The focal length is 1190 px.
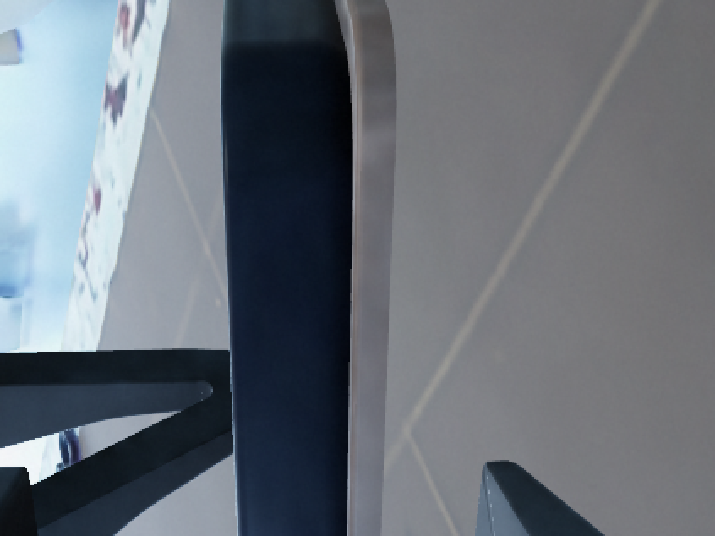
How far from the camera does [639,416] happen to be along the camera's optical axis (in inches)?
17.54

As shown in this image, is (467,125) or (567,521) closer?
(567,521)

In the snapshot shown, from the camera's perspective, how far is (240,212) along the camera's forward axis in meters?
0.102

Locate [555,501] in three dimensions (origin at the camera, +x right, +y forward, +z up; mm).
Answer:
(17, 101, -20)

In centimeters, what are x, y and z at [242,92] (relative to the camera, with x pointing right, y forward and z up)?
(-1.0, 10.1, 1.5)

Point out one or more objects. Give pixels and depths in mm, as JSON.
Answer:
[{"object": "smartphone", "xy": [311, 17], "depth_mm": 112}]

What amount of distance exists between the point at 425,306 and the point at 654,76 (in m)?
0.190

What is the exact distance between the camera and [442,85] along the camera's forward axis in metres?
0.546

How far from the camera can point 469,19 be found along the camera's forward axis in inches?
20.56

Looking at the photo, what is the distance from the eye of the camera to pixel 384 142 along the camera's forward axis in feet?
0.322

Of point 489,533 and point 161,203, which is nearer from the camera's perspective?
point 489,533

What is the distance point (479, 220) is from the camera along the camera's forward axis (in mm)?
529

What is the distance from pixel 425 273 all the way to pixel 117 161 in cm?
51.5

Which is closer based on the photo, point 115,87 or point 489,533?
point 489,533

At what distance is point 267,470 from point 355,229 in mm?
28

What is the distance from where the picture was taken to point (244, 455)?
114 millimetres

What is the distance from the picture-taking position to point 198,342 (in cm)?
87.6
